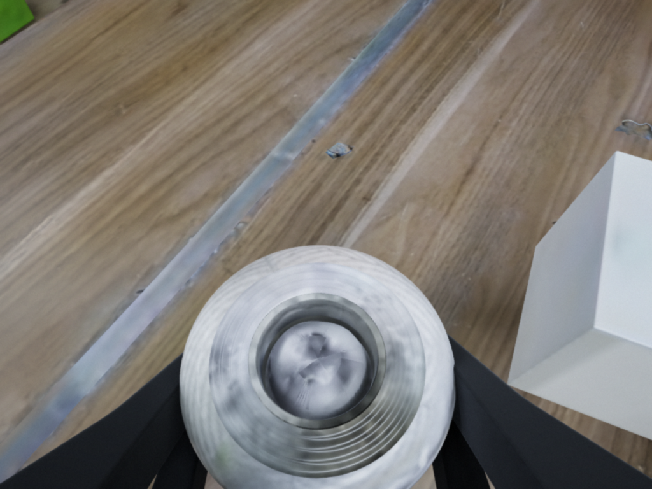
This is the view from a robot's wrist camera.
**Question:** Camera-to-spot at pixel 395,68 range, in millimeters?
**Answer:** ~405mm

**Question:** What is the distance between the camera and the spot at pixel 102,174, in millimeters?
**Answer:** ~347mm

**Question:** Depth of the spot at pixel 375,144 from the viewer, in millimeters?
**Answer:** ~365mm

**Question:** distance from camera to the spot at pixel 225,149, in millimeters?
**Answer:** ~360mm

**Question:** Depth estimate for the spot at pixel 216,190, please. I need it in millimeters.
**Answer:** ~343mm

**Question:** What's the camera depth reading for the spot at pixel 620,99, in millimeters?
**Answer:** ~393mm

